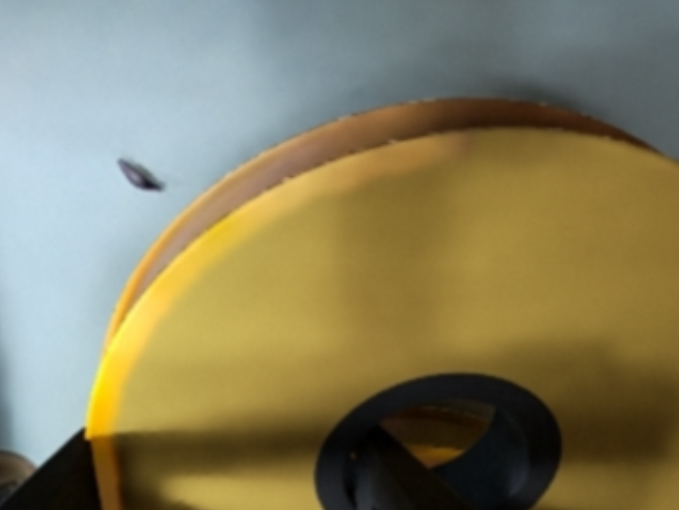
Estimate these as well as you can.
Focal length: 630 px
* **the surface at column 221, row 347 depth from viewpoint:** 3.7 inches
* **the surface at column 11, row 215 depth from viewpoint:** 5.1 inches
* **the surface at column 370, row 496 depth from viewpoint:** 4.1 inches
